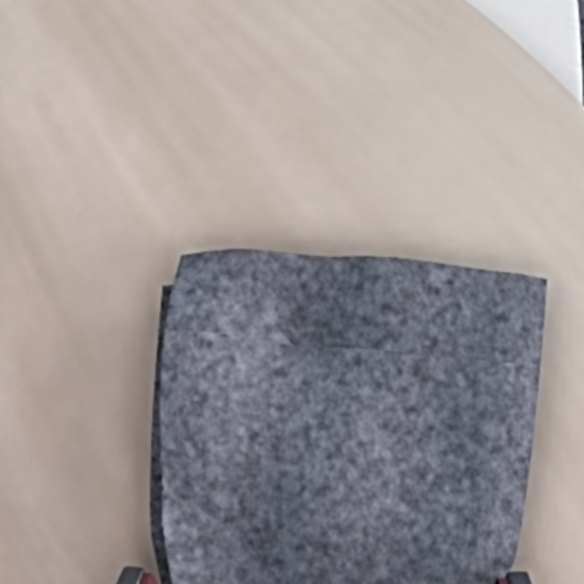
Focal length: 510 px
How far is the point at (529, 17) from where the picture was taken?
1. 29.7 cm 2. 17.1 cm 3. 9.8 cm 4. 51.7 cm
2

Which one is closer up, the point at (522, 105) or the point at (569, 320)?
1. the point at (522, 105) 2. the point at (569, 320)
2

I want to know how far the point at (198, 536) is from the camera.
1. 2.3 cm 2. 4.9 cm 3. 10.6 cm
3

